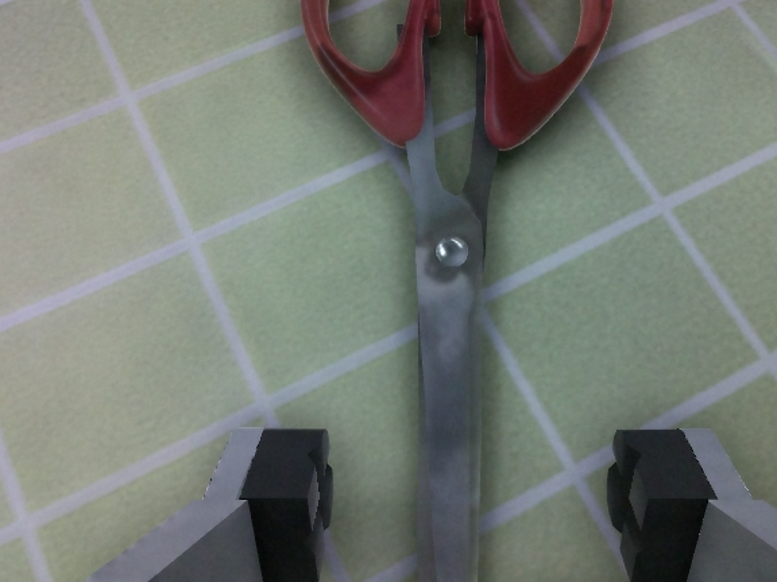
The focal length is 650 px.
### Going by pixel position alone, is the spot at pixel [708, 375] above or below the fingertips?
In the frame, the spot at pixel [708, 375] is above the fingertips.

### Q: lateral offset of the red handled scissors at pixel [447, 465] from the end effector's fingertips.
The left/right displacement of the red handled scissors relative to the tool tip is 4mm to the left.

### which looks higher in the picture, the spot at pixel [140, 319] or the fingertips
The spot at pixel [140, 319] is higher in the picture.

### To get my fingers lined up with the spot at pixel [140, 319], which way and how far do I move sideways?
The horizontal offset in the image from the tool tip to the spot at pixel [140, 319] is 65mm to the left.

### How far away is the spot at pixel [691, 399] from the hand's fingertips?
The spot at pixel [691, 399] is located 49mm from the end effector's fingertips.

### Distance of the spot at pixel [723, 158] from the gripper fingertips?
Right now, the spot at pixel [723, 158] is 90mm from the gripper tips.

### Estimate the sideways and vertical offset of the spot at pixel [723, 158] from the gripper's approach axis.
To line the gripper up with the spot at pixel [723, 158] in its own frame, it should move 59mm to the right and 34mm up.

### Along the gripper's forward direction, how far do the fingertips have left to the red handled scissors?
Counting only the direction the gripper points, the red handled scissors are ahead of the jaw tips by 6mm.

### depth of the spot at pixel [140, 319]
The spot at pixel [140, 319] has a depth from the camera of 130mm.

